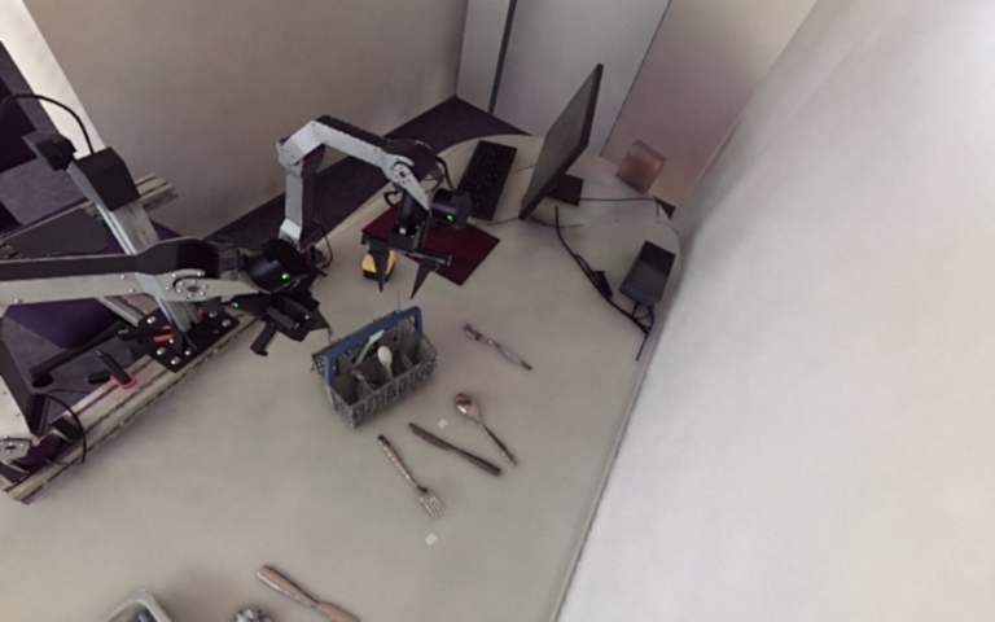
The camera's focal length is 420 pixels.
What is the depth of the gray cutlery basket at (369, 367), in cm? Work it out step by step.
Actual size ≈ 23.5 cm
Edges: (327, 394), (426, 335)
Size in pixels = √((426 - 327)² + (394 - 335)²) = 115 px
Depth = focal length · actual size / size in pixels = 420 · 23.5 / 115 = 85.8 cm
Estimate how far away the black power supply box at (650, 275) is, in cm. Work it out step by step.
Actual size ≈ 12.2 cm
Edges: (631, 266), (666, 283)
Size in pixels = √((666 - 631)² + (283 - 266)²) = 39 px
Depth = focal length · actual size / size in pixels = 420 · 12.2 / 39 = 131.4 cm
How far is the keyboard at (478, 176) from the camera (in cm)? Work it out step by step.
Actual size ≈ 15.8 cm
Edges: (463, 171), (505, 186)
Size in pixels = √((505 - 463)² + (186 - 171)²) = 45 px
Depth = focal length · actual size / size in pixels = 420 · 15.8 / 45 = 147.5 cm
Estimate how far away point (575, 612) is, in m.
0.719
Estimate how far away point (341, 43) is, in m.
2.122
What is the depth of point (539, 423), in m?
1.006
